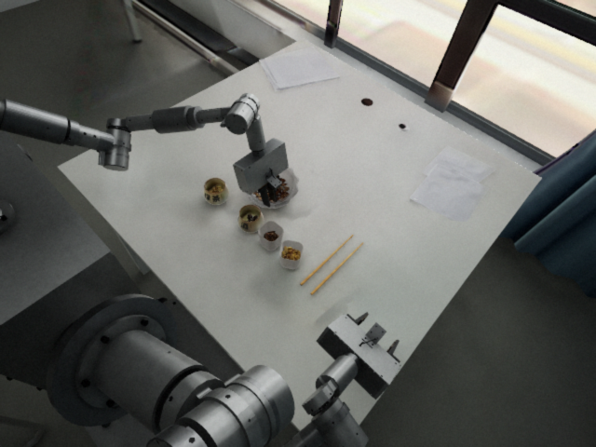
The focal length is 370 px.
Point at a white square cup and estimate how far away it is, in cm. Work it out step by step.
Pixel: (283, 262)
Edge pixels: (287, 268), (293, 241)
Size in pixels = sqrt((293 - 287)^2 + (268 - 241)^2) = 28 px
Physical size ≈ 8.0 cm
Distance from the camera = focal length * physical size / size in pixels = 370 * 8.0 / 28 = 105.7 cm
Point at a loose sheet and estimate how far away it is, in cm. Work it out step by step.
Pixel: (453, 201)
Edge pixels: (423, 181), (476, 207)
Size in pixels = sqrt((476 - 423)^2 + (207 - 181)^2) = 59 px
Physical size ≈ 19.5 cm
Distance from the camera = focal length * physical size / size in pixels = 370 * 19.5 / 59 = 122.3 cm
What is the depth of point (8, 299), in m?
0.413
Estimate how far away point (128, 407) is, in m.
0.399
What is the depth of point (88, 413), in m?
0.448
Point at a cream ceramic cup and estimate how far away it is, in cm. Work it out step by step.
Pixel: (245, 210)
Edge pixels: (250, 204), (250, 232)
Size in pixels = 232 - 204 = 28 px
Physical size ≈ 8.7 cm
Distance from the camera = focal length * physical size / size in pixels = 370 * 8.7 / 28 = 115.0 cm
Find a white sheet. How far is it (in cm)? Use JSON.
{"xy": [460, 163], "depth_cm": 135.2}
